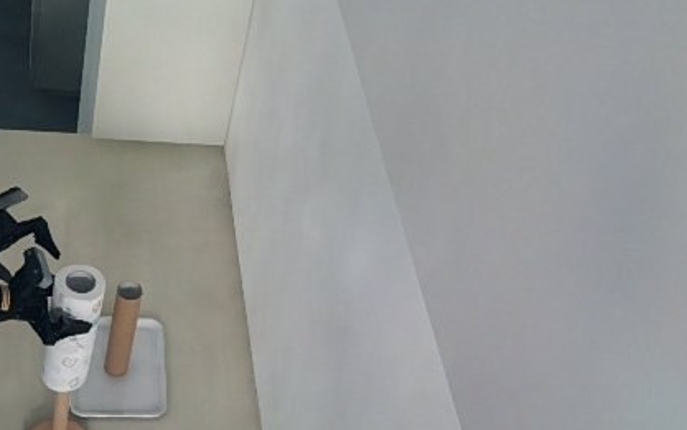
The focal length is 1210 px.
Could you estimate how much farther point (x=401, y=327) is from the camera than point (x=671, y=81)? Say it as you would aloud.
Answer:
Two feet
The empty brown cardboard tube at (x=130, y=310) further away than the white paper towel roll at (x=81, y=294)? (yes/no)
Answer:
Yes
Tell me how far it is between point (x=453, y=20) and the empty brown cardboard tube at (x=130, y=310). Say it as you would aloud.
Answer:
Four feet
